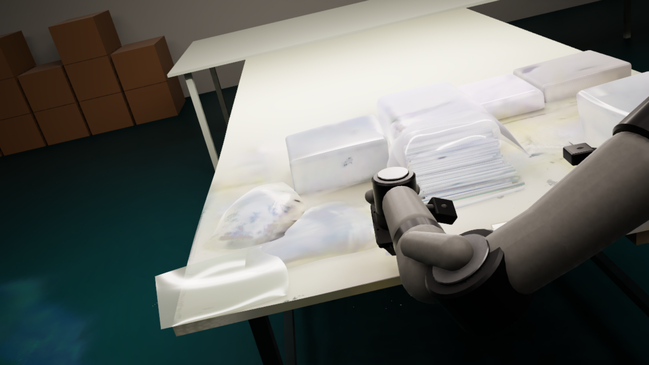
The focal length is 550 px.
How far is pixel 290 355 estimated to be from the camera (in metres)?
1.70

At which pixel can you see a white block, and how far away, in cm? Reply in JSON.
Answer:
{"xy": [342, 152], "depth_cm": 134.1}

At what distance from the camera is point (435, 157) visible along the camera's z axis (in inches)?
50.30

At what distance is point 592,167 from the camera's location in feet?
1.62

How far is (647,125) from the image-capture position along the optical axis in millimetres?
480

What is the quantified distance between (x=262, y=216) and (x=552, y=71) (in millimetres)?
1011

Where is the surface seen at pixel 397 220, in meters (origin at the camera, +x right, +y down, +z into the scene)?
(0.090, 0.047, 0.679)

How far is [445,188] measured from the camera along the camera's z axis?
3.992 feet

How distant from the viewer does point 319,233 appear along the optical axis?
116.1 cm

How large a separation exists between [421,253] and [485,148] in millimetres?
779

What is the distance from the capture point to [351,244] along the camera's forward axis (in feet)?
3.63

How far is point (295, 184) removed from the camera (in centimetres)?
138.2

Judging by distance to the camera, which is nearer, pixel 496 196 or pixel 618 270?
pixel 496 196

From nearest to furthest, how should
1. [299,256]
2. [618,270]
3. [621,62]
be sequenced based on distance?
1. [299,256]
2. [621,62]
3. [618,270]

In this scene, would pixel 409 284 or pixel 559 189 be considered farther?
pixel 409 284

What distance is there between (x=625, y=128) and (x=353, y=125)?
968 millimetres

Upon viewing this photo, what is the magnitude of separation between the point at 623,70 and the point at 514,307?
1.33 metres

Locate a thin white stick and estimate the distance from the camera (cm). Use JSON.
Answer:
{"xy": [506, 192], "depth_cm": 117.0}

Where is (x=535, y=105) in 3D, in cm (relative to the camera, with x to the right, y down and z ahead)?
(58.8, -21.5, 153.9)

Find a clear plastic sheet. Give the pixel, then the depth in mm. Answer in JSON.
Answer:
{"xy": [260, 283], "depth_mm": 1047}
